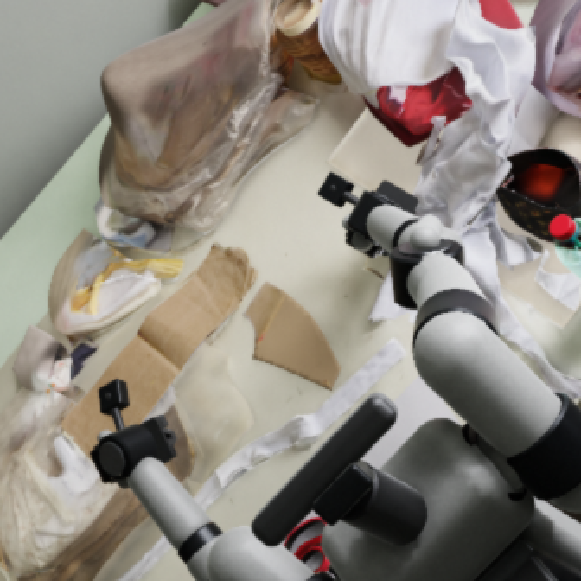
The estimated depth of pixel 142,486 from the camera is 1.66 m.
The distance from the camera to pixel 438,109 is 1.92 m.
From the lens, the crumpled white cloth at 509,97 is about 1.76 m away.
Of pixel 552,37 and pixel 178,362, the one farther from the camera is pixel 178,362.
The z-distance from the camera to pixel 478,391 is 1.20 m.
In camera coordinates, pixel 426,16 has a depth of 1.96 m.
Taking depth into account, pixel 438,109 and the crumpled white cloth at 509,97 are 0.18 m apart.
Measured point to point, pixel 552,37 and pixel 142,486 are 0.86 m apart.
